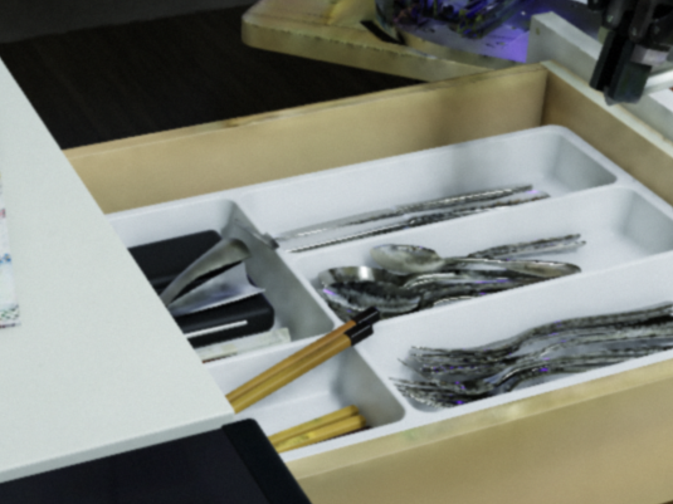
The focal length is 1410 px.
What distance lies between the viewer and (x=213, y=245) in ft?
3.214

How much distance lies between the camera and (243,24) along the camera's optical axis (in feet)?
4.637

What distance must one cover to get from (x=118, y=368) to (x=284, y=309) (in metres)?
0.320

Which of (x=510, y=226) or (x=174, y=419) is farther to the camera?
(x=510, y=226)

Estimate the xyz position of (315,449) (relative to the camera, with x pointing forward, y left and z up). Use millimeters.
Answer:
(775, 12, -108)

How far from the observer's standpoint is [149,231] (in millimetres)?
992

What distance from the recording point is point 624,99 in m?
0.904

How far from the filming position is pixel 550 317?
3.081ft

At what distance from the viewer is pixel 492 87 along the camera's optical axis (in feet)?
3.654

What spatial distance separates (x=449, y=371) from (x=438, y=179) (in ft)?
0.758

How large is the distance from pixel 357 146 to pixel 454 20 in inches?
13.81

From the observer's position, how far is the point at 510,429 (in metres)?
0.756

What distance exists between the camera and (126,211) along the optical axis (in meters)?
0.984

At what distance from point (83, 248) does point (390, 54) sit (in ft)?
2.297

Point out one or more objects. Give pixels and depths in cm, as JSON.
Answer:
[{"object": "chopstick", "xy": [349, 336], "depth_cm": 85.5}, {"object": "metallic utensil", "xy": [327, 224], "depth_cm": 104.8}]

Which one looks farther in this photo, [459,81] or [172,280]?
[459,81]

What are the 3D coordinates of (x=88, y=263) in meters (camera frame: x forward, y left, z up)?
(0.703, 0.124, -0.006)
